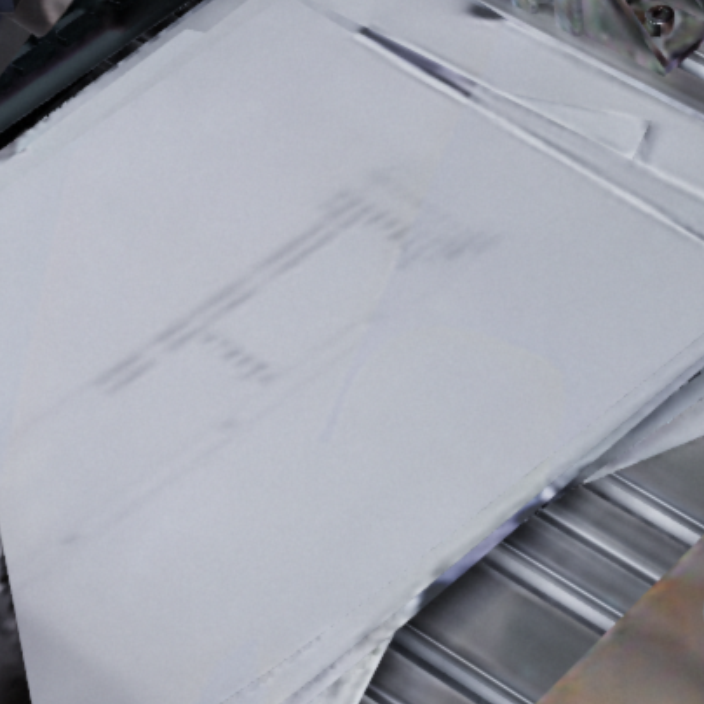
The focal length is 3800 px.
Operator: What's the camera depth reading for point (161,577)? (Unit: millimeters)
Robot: It's roughly 1074 millimetres from the lens.
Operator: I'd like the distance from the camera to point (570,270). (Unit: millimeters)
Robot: About 1149 millimetres.
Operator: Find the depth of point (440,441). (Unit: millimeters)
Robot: Its depth is about 1104 millimetres.
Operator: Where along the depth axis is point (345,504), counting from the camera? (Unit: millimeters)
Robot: Looks like 1090 millimetres.
